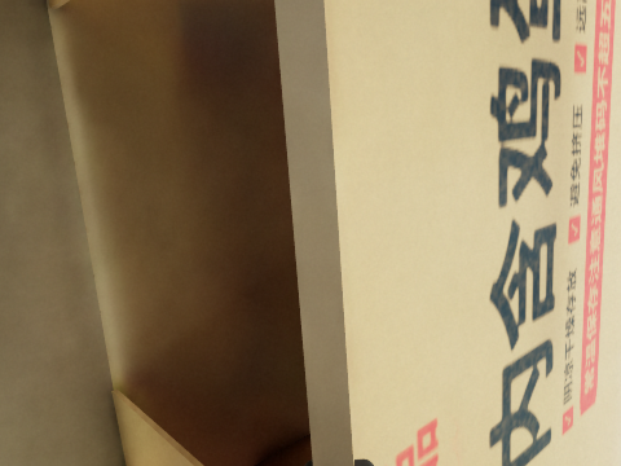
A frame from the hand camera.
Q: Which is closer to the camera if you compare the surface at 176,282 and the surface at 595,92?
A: The surface at 595,92.
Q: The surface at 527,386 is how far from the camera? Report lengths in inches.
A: 12.9 inches.
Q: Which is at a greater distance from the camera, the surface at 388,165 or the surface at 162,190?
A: The surface at 162,190.
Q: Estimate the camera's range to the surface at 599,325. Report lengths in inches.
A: 15.5 inches.
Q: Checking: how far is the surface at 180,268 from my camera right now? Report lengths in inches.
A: 19.7 inches.
